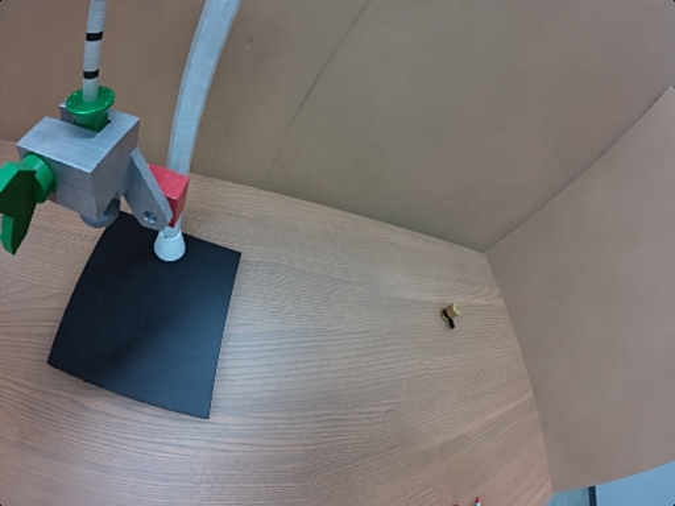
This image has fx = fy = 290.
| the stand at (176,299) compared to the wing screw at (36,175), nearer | wing screw |
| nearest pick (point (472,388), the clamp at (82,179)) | clamp at (82,179) |
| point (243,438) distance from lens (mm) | 275 |
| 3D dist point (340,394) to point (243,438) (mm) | 147 |
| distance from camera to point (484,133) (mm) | 457 |
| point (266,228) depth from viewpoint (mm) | 463 |
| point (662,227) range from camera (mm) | 354 |
